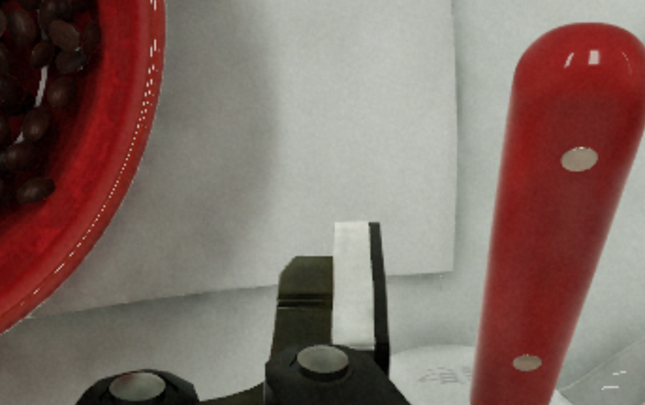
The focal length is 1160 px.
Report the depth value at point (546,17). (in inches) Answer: Close to 12.4in.
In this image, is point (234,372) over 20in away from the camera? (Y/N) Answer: N
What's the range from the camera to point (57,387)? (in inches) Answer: I'd say 12.5in.
